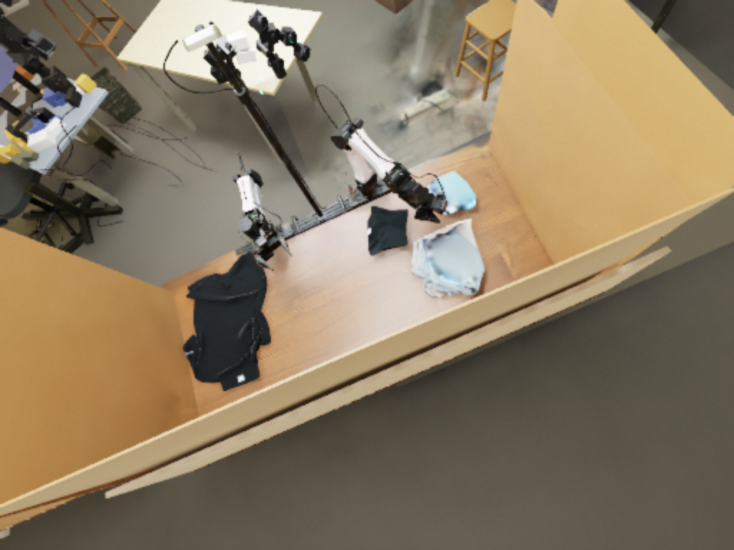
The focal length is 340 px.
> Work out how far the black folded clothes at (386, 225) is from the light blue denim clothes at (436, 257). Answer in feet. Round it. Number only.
1
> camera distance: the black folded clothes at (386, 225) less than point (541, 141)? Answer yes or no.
no
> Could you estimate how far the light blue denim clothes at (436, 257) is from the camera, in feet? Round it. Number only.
5
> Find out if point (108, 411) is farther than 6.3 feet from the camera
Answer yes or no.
no
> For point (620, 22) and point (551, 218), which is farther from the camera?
point (551, 218)
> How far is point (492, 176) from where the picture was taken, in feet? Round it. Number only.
5
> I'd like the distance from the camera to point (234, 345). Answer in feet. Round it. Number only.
5
